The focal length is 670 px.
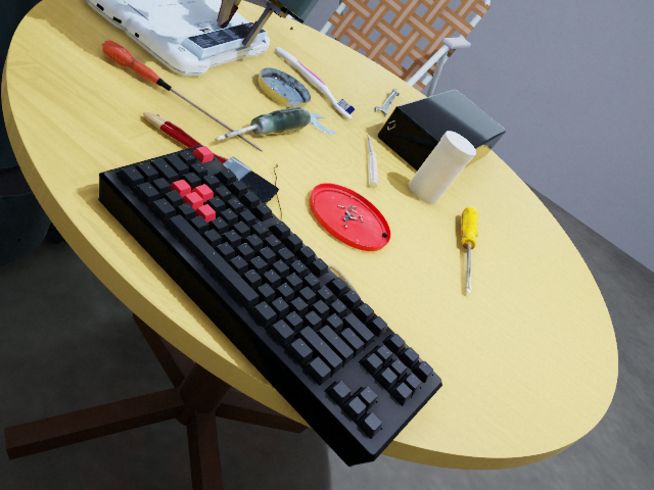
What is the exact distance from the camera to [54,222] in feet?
2.091

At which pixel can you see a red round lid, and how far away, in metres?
[372,235], 0.876 metres

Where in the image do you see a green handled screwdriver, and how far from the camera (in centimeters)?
[290, 119], 94.1 centimeters

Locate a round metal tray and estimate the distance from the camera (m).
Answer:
[270,80], 1.065 m

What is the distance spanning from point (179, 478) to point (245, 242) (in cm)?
85.1

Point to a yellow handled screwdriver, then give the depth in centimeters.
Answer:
(467, 231), 99.2 centimeters

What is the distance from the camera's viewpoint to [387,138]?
1111 mm

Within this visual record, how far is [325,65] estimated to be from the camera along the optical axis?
4.069 ft

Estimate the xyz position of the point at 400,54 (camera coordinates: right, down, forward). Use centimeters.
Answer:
(28.5, -74.3, 261.3)

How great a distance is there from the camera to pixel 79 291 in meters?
1.552

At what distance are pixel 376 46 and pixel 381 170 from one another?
1742 mm

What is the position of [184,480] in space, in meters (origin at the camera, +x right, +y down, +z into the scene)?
(-0.286, 0.472, 1.343)

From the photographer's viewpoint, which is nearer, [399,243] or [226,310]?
[226,310]

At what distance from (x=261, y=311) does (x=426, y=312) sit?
0.910ft

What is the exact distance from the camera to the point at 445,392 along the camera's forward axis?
0.720 metres

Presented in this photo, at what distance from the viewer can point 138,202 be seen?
2.099 feet

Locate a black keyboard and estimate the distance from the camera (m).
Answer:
[359, 373], 0.620 m

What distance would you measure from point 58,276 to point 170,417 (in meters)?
0.487

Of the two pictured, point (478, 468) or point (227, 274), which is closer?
point (227, 274)

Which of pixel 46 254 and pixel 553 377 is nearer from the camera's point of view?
pixel 553 377

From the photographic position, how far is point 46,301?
1.485m

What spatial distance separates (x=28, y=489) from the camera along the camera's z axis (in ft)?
3.861
